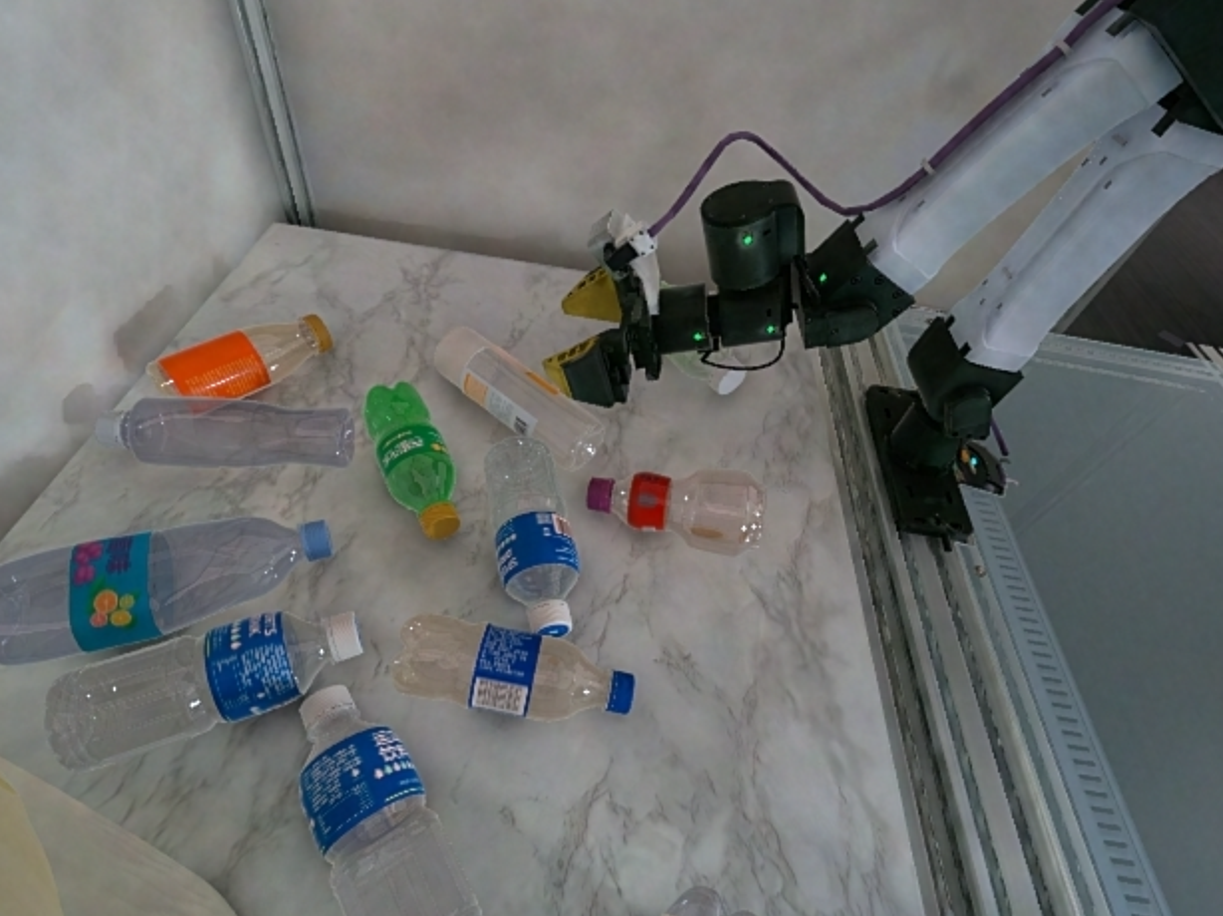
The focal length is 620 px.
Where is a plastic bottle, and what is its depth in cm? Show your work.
Pixel: (168, 691)
Opposite edges: (175, 638), (203, 732)
Span in pixels = √((203 - 175)² + (732 - 638)²) = 98 px
Actual span ≈ 6.2 cm
Distance from the camera = focal length · actual span / span in pixels = 620 · 6.2 / 98 = 39.2 cm
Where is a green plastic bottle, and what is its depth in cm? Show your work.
Pixel: (399, 417)
Opposite edges: (378, 461), (441, 435)
Span in pixels = √((441 - 378)² + (461 - 435)²) = 68 px
Actual span ≈ 5.7 cm
Distance from the camera = focal length · actual span / span in pixels = 620 · 5.7 / 68 = 52.0 cm
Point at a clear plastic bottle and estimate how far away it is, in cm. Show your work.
Pixel: (550, 411)
Opposite edges: (468, 361), (595, 454)
Span in pixels = √((595 - 468)² + (454 - 361)²) = 157 px
Actual span ≈ 15.2 cm
Distance from the camera = focal length · actual span / span in pixels = 620 · 15.2 / 157 = 60.0 cm
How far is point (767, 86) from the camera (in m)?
0.691
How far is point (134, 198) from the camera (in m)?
0.567
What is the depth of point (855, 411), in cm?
70.6
